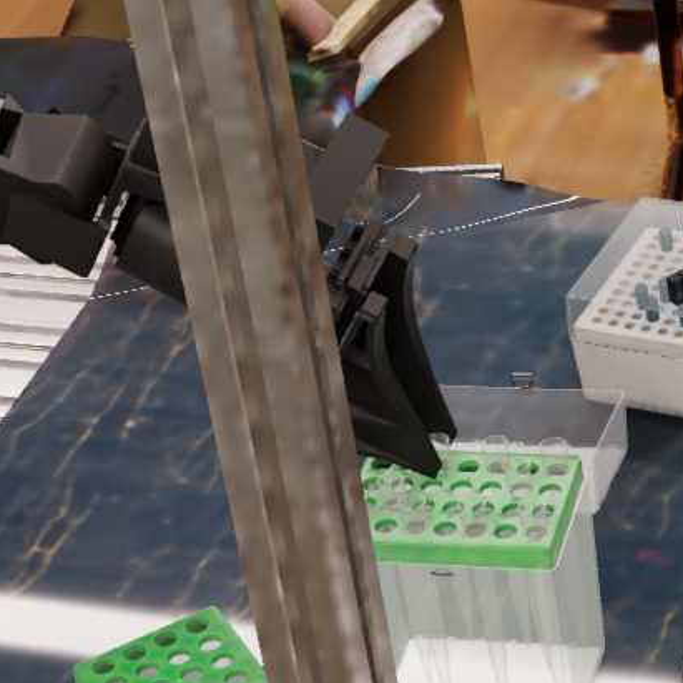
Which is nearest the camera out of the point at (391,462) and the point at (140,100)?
Looks like the point at (391,462).
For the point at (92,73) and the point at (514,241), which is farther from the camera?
The point at (92,73).
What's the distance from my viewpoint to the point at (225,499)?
The point at (225,499) sits about 6.4 ft away.
